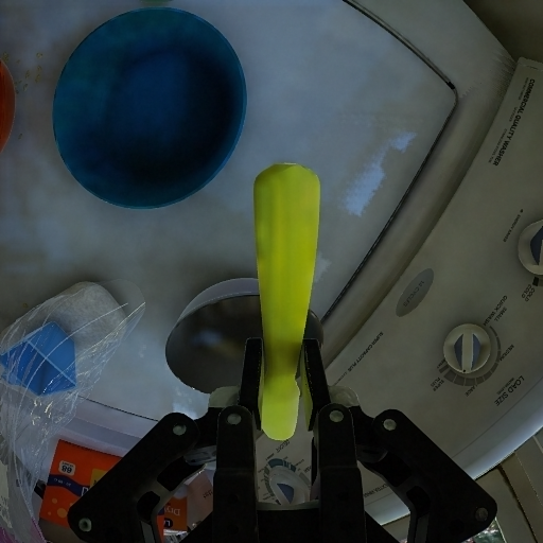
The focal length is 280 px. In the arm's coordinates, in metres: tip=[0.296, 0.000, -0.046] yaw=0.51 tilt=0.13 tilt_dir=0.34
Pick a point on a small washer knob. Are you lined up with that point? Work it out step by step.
Small washer knob: at (483, 346)
Going straight down, the gripper lands at: (270, 296)
Offset right in the picture ≈ 0.153 m
Offset up in the picture ≈ -0.032 m
Picture right, in the arm's axes = (cos(yaw), sin(yaw)) = (cos(0.51), sin(0.51)) = (0.873, 0.488)
Picture up, in the arm's axes = (-sin(yaw), cos(yaw)) = (-0.488, 0.873)
Move = offset right · picture right + offset up · picture up = 0.153 · (0.873, 0.488) + (-0.032) · (-0.488, 0.873) = (0.149, 0.047) m
Target = tip + move = (0.296, 0.000) + (0.149, 0.047) = (0.445, 0.047) m
Distance to move = √(0.149² + 0.047²) = 0.156 m
Lined up (within 0.02 m)? 0.156 ≥ 0.02, so no
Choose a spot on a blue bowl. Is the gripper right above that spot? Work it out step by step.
Blue bowl: at (158, 70)
Going straight down, the gripper lands at: (270, 296)
Offset right in the picture ≈ -0.064 m
Offset up in the picture ≈ 0.140 m
Picture right, in the arm's axes = (cos(yaw), sin(yaw)) = (cos(0.51), sin(0.51)) = (0.873, 0.488)
Picture up, in the arm's axes = (-sin(yaw), cos(yaw)) = (-0.488, 0.873)
Move = offset right · picture right + offset up · picture up = -0.064 · (0.873, 0.488) + 0.140 · (-0.488, 0.873) = (-0.124, 0.091) m
Target = tip + move = (0.296, 0.000) + (-0.124, 0.091) = (0.172, 0.091) m
Distance to move = √((-0.124)² + 0.091²) = 0.154 m
Lined up (within 0.02 m)? 0.154 ≥ 0.02, so no
